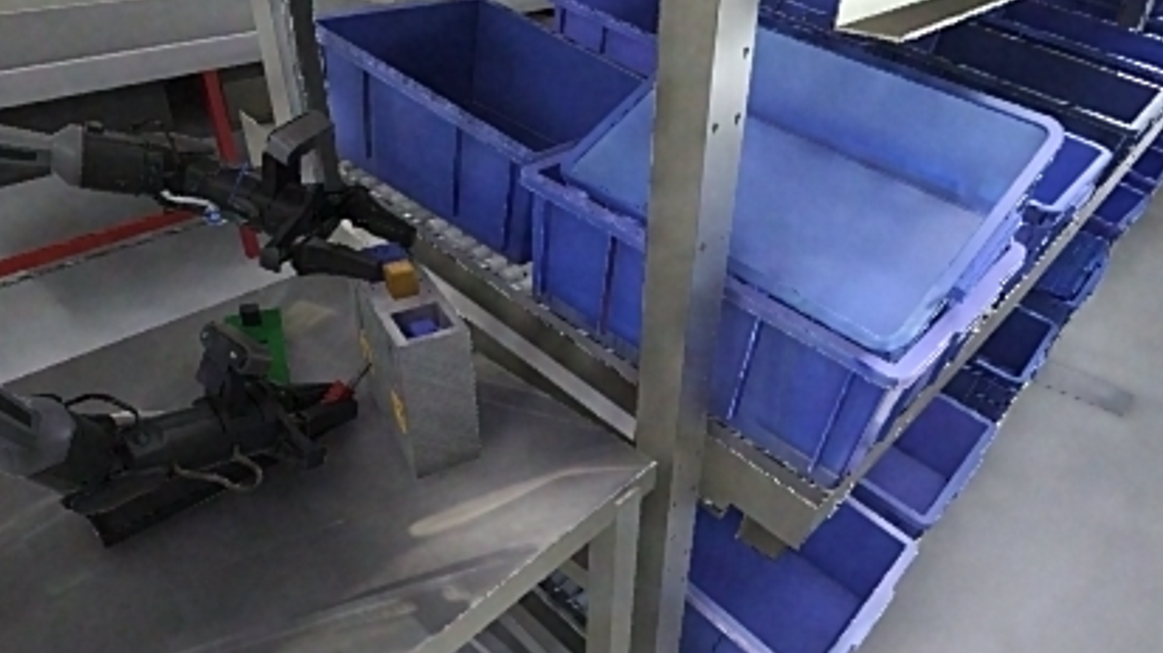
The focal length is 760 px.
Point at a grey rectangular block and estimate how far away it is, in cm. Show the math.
Position in the image: (423, 370)
Edges: (400, 262), (439, 469)
Span in the image = √((439 - 400)² + (469 - 262)²) = 211 px
Real span ≈ 20.3 cm
Distance from the camera = focal length × real span / span in the image = 760 × 20.3 / 211 = 73.1 cm
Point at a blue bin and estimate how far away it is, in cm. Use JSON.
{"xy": [834, 392], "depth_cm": 72.2}
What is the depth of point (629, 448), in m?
0.786
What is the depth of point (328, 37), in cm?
106.0
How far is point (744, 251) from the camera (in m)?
0.935
